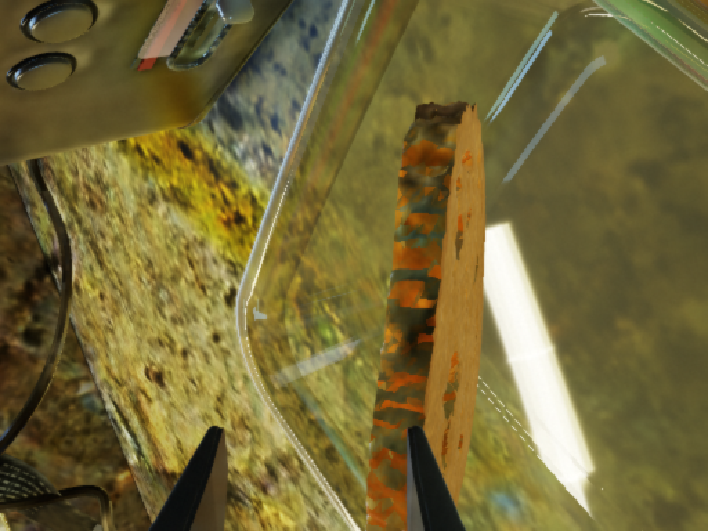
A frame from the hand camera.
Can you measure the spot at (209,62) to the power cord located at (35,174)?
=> approximately 12.9 in
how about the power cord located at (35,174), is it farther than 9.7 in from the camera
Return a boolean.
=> true
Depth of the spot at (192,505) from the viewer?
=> approximately 4.6 in
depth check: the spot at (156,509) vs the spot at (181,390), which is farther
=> the spot at (156,509)
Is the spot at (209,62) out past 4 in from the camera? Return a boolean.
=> true
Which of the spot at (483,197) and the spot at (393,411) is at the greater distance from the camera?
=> the spot at (483,197)
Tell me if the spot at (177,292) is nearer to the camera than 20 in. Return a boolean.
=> true
